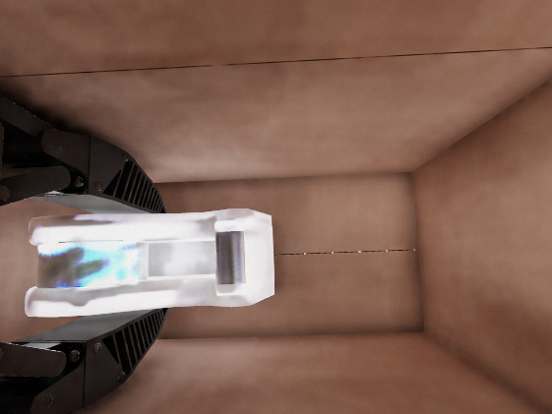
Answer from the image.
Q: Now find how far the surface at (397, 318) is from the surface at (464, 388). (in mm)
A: Roughly 80 millimeters
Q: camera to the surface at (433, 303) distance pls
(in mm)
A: Roughly 179 millimeters
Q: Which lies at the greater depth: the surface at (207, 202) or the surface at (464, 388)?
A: The surface at (207, 202)
